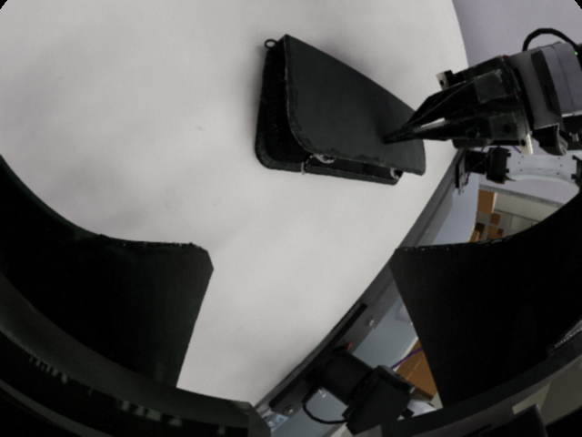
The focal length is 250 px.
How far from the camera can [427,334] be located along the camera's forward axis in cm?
7.6

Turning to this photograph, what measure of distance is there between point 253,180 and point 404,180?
9.79 inches

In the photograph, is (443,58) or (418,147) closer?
(418,147)

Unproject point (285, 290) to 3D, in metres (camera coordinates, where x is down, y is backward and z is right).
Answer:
(0.069, -0.230, -0.006)

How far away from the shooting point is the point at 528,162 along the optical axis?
352 millimetres

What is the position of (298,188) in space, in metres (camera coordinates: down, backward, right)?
(-0.026, -0.211, 0.007)

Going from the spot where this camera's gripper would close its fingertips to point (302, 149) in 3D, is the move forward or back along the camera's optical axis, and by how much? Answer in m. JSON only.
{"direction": "forward", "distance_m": 0.084}

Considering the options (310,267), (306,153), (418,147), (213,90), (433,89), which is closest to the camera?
(213,90)

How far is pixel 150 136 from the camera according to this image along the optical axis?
128 mm

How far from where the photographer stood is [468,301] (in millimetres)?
56

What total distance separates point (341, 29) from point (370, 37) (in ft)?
0.18

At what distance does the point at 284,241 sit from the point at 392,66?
265 millimetres

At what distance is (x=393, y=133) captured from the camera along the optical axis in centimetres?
19.2

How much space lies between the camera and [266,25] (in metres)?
0.15

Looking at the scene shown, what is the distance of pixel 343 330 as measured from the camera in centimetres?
30.7

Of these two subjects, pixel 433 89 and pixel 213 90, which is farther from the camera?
pixel 433 89

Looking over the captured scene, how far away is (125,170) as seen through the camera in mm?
123

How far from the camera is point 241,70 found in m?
0.15

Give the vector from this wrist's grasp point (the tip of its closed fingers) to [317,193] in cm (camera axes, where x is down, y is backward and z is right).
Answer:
(-3.4, -11.9, 2.0)

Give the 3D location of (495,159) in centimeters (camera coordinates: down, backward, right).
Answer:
(-14.5, -45.1, 50.4)

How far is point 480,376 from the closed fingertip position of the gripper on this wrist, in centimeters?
8.7

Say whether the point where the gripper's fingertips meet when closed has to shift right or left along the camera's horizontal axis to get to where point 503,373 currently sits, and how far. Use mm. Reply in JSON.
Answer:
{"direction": "right", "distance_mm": 50}

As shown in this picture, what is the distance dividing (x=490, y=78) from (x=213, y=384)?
355 mm

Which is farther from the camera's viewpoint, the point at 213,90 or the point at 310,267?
the point at 310,267

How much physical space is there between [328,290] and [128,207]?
8.82 inches

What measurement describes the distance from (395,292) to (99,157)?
462mm

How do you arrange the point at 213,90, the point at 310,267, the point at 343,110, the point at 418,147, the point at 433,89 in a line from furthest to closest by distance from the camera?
the point at 433,89 > the point at 418,147 > the point at 310,267 > the point at 343,110 > the point at 213,90
